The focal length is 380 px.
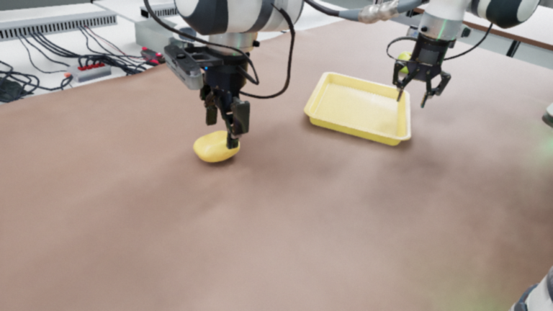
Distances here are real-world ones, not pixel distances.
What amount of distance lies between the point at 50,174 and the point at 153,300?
1.069ft

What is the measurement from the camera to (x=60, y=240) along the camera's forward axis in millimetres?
542

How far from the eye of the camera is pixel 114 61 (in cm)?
101.2

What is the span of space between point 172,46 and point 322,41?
1.019m

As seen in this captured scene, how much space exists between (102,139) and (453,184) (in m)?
0.744

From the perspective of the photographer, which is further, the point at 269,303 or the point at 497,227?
the point at 497,227

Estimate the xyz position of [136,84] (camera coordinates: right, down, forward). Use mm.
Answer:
(-366, -186, 981)

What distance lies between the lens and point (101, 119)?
82.1 cm

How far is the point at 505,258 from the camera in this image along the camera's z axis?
0.647 m

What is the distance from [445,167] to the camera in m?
0.865

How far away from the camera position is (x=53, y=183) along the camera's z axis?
63.6 centimetres

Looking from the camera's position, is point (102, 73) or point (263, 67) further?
point (263, 67)

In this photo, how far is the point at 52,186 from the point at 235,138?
12.56 inches

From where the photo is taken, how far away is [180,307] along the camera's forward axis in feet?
1.588

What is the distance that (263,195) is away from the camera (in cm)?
69.0

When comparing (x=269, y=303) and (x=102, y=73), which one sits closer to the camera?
(x=269, y=303)

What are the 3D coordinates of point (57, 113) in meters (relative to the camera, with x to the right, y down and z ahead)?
(-0.476, -0.091, 0.815)
